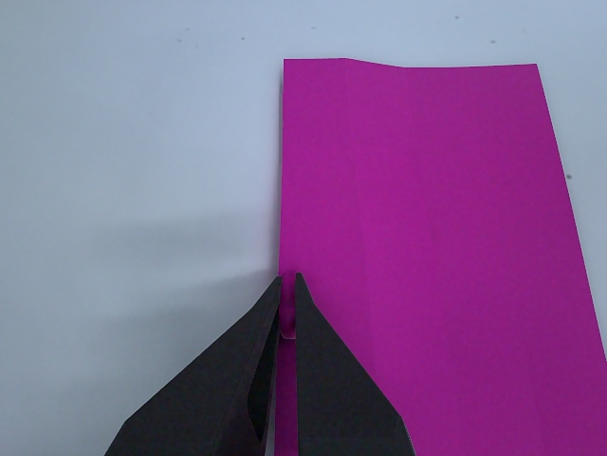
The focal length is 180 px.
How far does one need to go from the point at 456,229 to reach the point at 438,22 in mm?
198

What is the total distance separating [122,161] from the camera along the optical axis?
0.482ft

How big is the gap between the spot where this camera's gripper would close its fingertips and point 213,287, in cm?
5.9

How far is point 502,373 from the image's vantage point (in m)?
0.116

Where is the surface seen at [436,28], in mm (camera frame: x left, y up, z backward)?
(-124, 186, -171)

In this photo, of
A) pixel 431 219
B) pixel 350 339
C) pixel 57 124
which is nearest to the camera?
pixel 350 339

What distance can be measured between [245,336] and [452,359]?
133 millimetres

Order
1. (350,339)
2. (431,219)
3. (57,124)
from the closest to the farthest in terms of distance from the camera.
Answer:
1. (350,339)
2. (431,219)
3. (57,124)

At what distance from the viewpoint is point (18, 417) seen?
115 mm

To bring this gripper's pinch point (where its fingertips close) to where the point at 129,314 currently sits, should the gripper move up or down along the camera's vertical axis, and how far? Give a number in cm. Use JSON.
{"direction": "down", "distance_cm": 2.8}

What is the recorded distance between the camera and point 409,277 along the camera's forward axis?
0.386ft

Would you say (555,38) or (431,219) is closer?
(431,219)

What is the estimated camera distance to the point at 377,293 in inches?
4.33

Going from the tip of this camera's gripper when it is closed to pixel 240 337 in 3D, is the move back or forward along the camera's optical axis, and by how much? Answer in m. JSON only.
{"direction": "back", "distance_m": 0.052}

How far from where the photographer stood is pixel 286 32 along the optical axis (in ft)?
0.558

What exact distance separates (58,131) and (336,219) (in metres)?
0.238

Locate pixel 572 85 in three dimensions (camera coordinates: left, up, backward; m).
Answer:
(-0.233, 0.123, -0.159)

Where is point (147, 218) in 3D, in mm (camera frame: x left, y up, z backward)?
(118, 8, -138)

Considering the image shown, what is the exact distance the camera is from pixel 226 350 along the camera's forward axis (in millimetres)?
52

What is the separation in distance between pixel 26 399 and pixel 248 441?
0.182 m

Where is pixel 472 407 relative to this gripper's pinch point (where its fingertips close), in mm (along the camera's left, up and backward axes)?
(-109, -75, -1)

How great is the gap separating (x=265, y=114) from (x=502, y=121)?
0.193 meters

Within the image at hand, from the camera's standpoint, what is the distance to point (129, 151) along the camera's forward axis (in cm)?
14.8

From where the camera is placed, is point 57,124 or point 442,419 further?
point 57,124

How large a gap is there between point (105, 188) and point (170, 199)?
0.052m

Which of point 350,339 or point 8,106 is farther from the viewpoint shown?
point 8,106

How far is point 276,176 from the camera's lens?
0.473 feet
